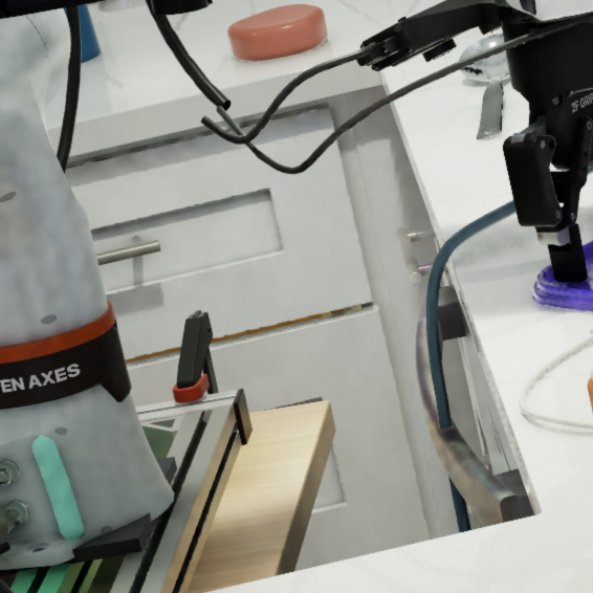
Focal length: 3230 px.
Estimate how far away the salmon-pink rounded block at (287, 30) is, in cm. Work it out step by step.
Actual size ≈ 9.2 cm
Edge pixels: (229, 43), (325, 22)
Size in pixels = √((325 − 229)² + (43 − 22)²) = 98 px
Depth = focal length × actual size ÷ size in pixels = 3230 × 9.2 ÷ 98 = 303.2 cm
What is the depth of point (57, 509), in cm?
223.1
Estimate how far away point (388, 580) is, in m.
1.606
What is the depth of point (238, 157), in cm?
294.9
